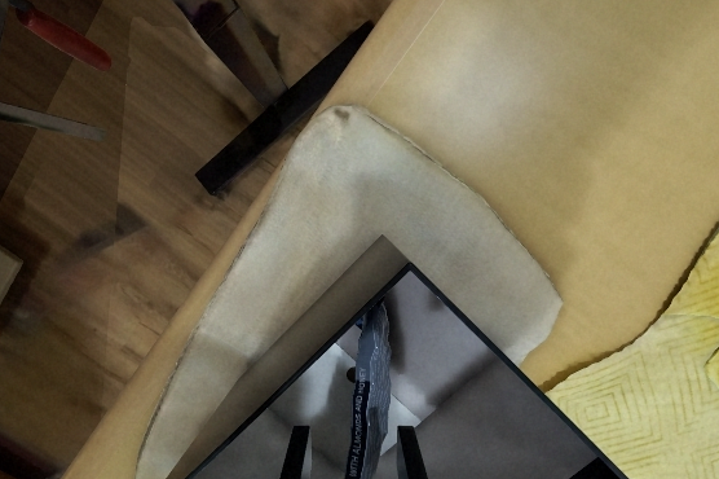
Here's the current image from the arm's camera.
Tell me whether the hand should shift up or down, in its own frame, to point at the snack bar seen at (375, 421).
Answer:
Down.
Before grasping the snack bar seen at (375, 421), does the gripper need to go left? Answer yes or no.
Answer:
No.
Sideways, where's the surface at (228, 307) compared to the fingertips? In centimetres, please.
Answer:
Left 8.9 cm.
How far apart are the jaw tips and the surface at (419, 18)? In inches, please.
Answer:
9.3 in.
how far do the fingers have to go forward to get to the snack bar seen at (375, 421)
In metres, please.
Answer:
0.027 m.
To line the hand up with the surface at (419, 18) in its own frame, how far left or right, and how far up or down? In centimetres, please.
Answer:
Right 4.0 cm and up 21.5 cm.
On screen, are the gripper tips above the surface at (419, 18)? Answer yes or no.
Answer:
No.
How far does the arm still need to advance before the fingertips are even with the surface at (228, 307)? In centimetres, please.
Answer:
8.6 cm.
